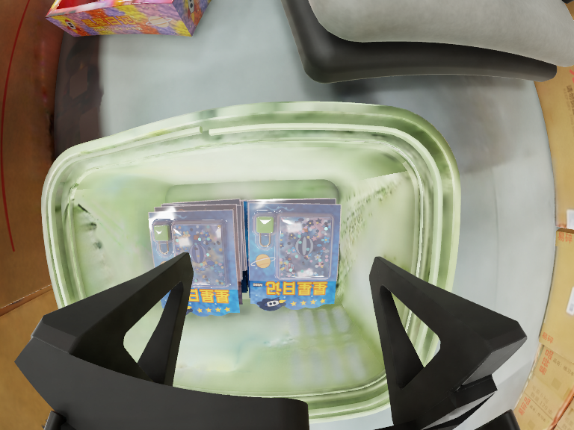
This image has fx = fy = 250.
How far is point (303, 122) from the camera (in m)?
0.147
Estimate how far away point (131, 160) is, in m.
0.151
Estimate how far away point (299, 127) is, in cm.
13.5
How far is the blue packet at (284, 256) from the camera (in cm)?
27.2
